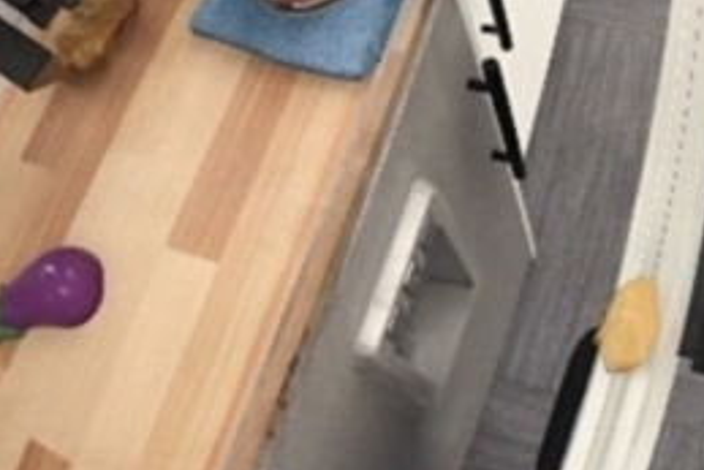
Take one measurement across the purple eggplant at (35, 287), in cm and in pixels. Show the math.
True size ≈ 3.3 cm
Edge pixels: (29, 260), (45, 328)
Apparent size = √((45 − 29)² + (328 − 260)²) = 70 px
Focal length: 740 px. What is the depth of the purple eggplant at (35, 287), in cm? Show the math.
Depth = focal length × true size / apparent size = 740 × 3.3 / 70 = 34.9 cm
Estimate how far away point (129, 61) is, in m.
0.397
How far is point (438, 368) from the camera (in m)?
0.550
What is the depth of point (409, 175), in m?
0.420
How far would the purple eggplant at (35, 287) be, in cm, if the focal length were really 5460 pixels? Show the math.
Depth = focal length × true size / apparent size = 5460 × 3.3 / 70 = 257.4 cm
